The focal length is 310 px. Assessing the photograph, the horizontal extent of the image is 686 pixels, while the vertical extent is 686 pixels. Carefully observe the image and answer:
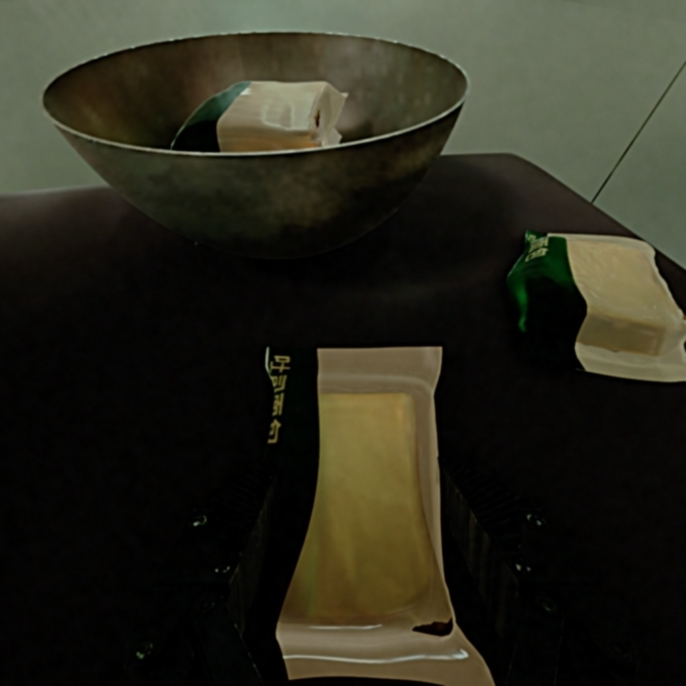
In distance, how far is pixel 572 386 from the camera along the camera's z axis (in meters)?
0.22

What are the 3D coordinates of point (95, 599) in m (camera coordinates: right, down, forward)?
(-0.121, 0.125, 0.149)

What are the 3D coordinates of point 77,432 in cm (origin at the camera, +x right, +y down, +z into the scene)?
(-17.3, 5.8, 19.9)

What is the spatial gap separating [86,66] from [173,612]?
1.150 feet

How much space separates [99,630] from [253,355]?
6.37 inches

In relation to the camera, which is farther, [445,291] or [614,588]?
[445,291]

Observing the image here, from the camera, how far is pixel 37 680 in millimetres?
133

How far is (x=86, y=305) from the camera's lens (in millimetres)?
268

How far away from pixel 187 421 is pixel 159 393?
0.03 m

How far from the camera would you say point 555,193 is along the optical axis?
388 millimetres

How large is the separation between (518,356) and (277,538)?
20.8cm

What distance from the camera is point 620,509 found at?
0.17 metres

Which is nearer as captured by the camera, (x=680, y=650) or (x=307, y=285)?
(x=680, y=650)

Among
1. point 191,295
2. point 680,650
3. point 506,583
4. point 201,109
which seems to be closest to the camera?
point 506,583

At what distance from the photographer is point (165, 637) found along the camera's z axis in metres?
0.07

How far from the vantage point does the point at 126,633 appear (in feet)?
0.47

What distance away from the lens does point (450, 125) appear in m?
0.19

